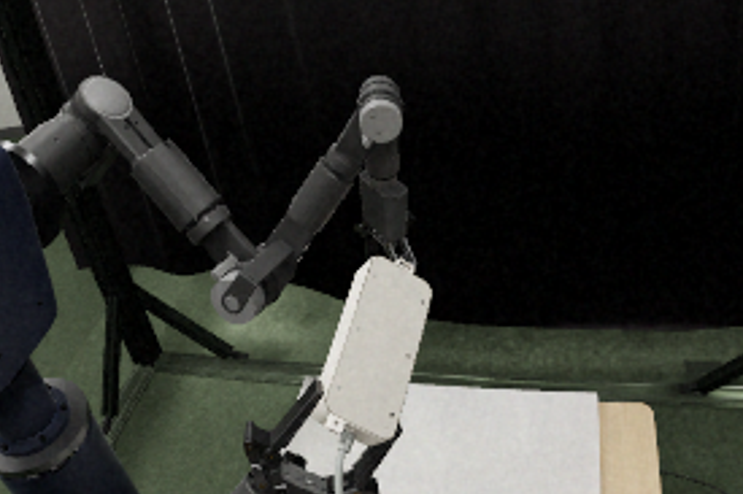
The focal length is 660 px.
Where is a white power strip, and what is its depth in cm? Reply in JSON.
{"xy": [360, 395], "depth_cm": 52.4}
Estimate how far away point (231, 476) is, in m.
1.766
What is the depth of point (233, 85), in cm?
197.0
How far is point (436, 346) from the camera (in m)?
2.010
